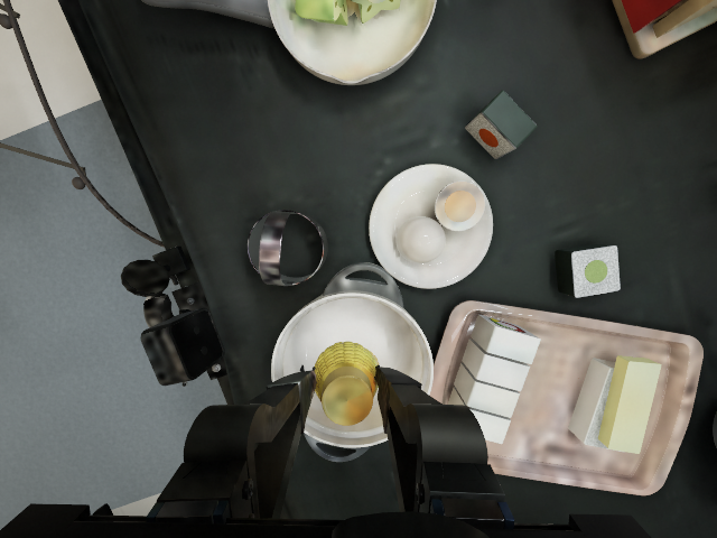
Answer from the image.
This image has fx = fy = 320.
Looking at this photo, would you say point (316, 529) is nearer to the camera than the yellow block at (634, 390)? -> yes
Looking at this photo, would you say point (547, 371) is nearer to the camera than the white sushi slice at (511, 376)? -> no
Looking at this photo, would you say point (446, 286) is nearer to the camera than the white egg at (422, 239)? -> no
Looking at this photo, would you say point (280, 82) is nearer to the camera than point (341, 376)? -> no
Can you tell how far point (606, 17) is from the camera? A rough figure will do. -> 25 cm or so.
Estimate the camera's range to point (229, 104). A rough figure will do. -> It's 26 cm away.
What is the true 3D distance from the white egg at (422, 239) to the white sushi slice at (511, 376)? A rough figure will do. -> Approximately 12 cm.
